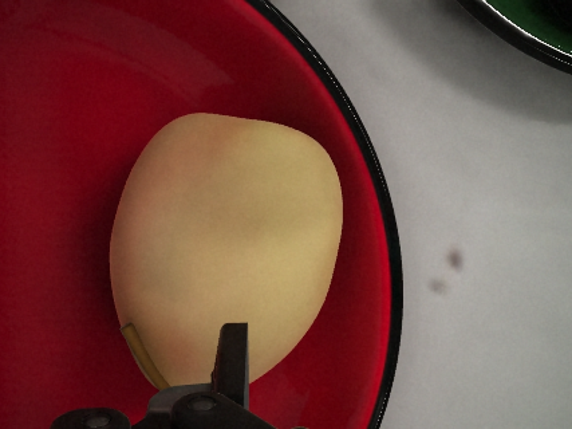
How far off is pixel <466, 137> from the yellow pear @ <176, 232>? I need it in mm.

128

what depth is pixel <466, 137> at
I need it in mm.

303

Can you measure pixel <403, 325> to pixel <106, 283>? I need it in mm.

109

